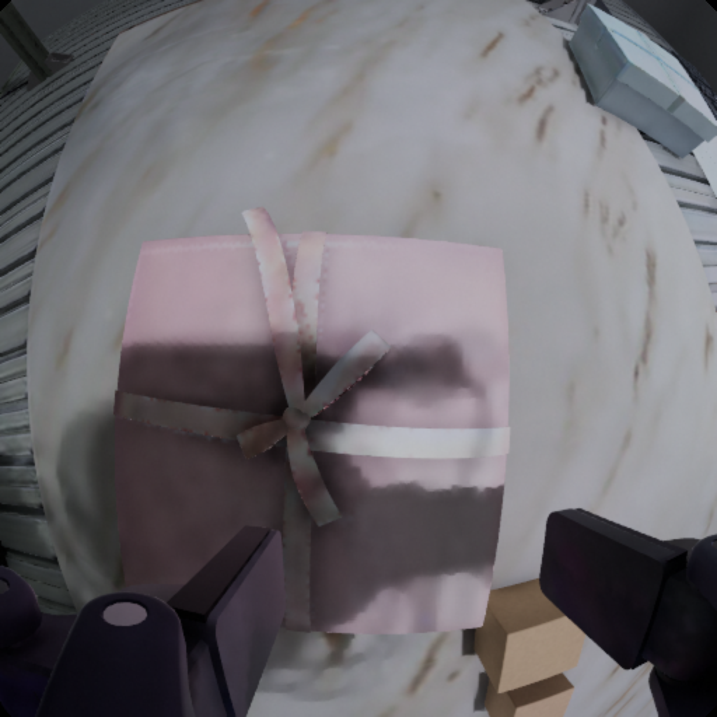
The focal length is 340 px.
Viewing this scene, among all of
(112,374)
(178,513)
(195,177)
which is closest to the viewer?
(178,513)

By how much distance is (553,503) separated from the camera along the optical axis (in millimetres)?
175

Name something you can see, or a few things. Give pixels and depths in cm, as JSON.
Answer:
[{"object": "light blue gift box", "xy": [611, 101], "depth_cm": 20.8}, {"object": "pink gift box lid", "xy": [381, 499], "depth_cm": 10.7}]

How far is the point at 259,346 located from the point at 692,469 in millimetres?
327

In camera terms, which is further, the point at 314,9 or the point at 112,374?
the point at 314,9

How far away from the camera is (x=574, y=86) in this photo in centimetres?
22.8

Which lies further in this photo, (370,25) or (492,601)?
(370,25)

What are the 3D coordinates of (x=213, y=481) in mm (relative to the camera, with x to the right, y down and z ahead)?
(-50, 43, 107)

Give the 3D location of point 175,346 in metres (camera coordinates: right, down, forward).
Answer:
(-0.067, -0.004, 0.114)

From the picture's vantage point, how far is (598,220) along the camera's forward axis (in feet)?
0.664

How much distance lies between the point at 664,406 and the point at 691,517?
0.368ft

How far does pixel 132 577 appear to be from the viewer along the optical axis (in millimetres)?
100

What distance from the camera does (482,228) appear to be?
19.9 cm

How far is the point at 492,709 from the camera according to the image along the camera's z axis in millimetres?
136

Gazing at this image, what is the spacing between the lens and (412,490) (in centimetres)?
10.8

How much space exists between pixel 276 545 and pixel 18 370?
0.977 feet

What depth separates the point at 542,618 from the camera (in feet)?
0.407

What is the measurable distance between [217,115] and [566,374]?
12.57 inches
